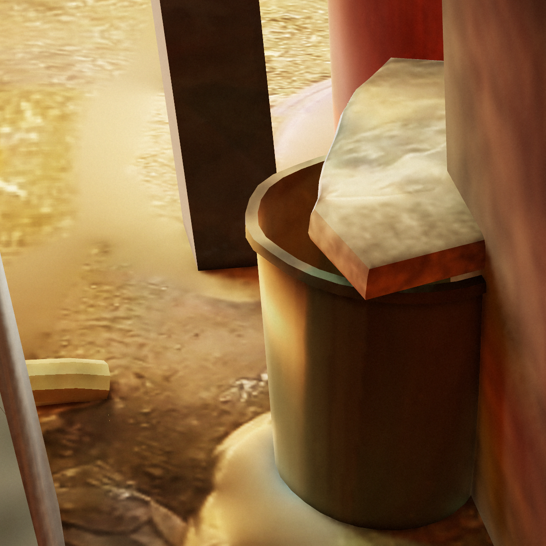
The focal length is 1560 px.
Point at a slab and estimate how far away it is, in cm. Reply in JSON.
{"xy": [391, 218], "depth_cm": 142.1}
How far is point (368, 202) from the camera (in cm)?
144.1
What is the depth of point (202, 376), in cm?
180.4
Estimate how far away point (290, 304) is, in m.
1.506
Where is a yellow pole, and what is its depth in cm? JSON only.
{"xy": [74, 384], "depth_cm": 174.5}
